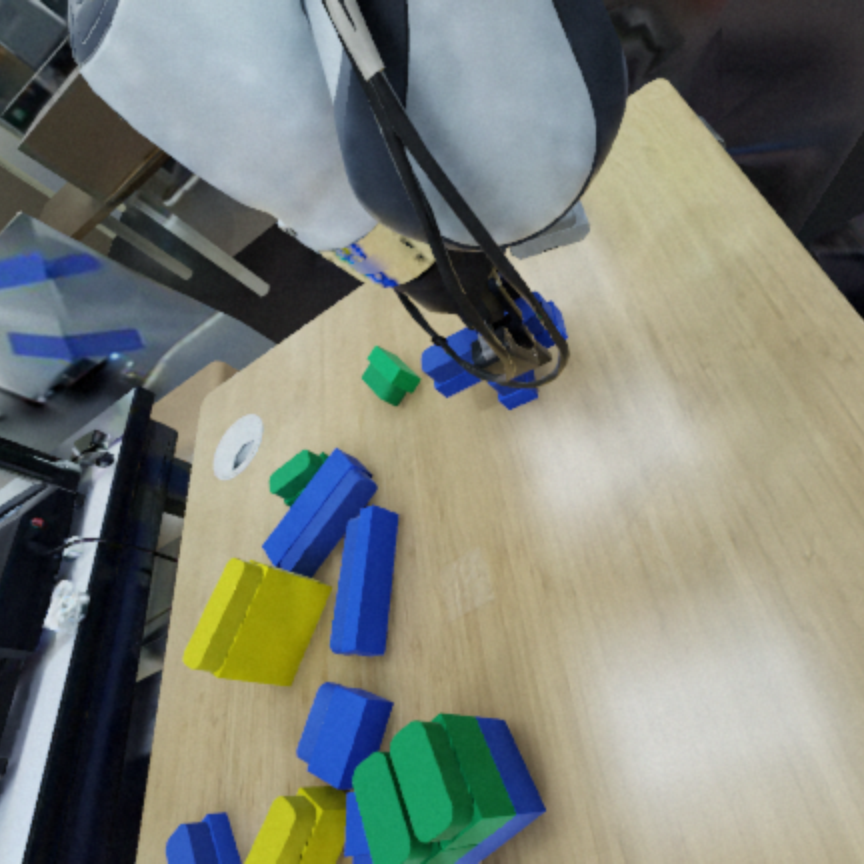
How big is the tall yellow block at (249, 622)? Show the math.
Real size ~ 10.1 cm
Edge pixels: (206, 604), (307, 647)
Size in pixels = sqrt((307 - 206)**2 + (647 - 604)**2) = 110 px
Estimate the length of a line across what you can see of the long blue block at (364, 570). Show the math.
Real size ~ 12.9 cm
Edge pixels: (356, 653), (372, 504)
Size in pixels = sqrt((372 - 356)**2 + (653 - 504)**2) = 150 px
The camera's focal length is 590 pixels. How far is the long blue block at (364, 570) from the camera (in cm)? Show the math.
Depth = focal length * real size / size in pixels = 590 * 12.9 / 150 = 50.7 cm
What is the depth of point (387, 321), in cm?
71.4
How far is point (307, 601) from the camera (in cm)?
54.6
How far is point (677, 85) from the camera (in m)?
1.826
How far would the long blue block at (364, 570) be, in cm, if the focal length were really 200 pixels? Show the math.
Depth = focal length * real size / size in pixels = 200 * 12.9 / 150 = 17.2 cm
